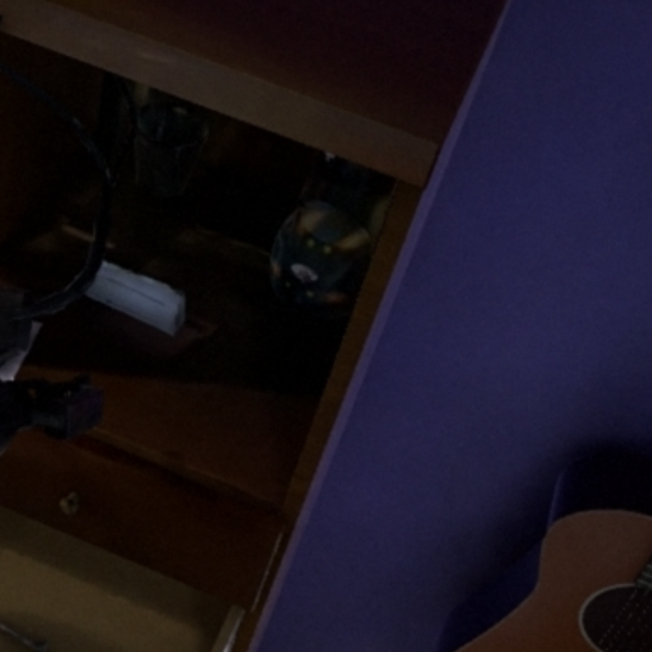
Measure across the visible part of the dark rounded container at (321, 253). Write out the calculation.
Physical size ≈ 10.1 cm
Edges: (300, 314), (338, 209)
Size in pixels = √((338 − 300)² + (314 − 209)²) = 112 px
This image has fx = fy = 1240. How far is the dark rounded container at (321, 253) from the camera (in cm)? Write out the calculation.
Depth = focal length × physical size / size in pixels = 1240 × 10.1 / 112 = 111.8 cm
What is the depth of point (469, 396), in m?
1.395
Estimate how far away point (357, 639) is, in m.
1.777
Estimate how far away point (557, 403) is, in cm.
135.5
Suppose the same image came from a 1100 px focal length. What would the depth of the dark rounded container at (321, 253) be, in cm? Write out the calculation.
Depth = focal length × physical size / size in pixels = 1100 × 10.1 / 112 = 99.2 cm
